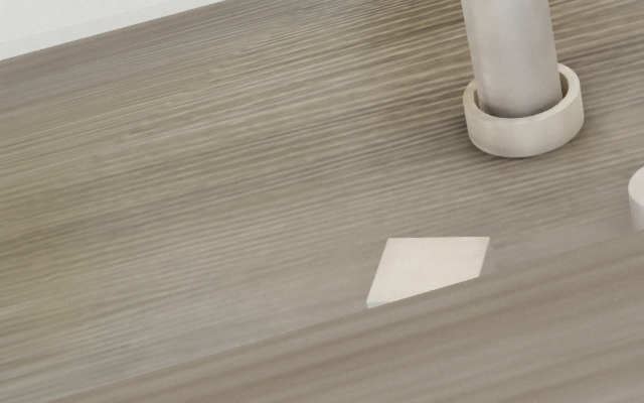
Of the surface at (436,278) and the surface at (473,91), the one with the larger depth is the surface at (473,91).
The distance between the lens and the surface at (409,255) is 61cm.
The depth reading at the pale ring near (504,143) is 74cm.
